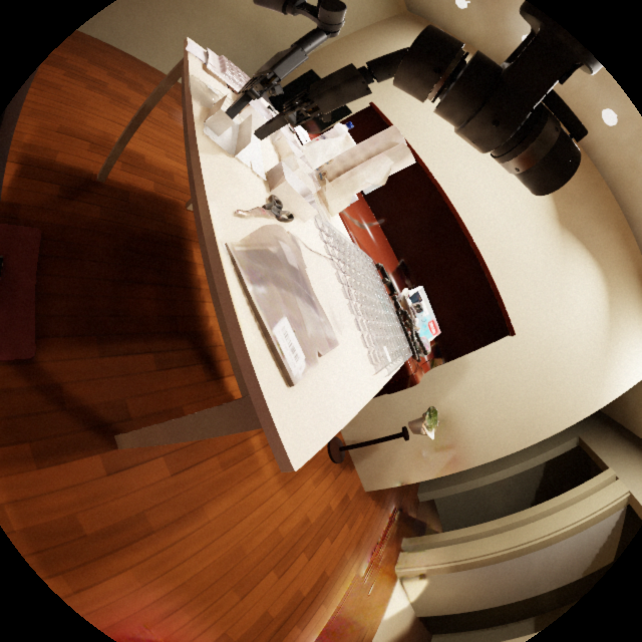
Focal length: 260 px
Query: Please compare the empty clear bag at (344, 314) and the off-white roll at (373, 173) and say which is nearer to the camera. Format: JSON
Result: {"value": "empty clear bag"}
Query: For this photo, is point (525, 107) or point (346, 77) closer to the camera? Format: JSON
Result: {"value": "point (525, 107)"}
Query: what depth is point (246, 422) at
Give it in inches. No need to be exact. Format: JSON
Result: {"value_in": 12}
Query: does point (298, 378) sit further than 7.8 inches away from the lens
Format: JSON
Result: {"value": true}
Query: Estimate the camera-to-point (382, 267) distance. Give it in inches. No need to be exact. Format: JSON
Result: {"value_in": 40}
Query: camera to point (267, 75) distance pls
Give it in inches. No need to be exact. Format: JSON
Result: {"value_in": 14}
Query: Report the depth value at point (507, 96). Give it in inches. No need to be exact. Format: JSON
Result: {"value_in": 4}
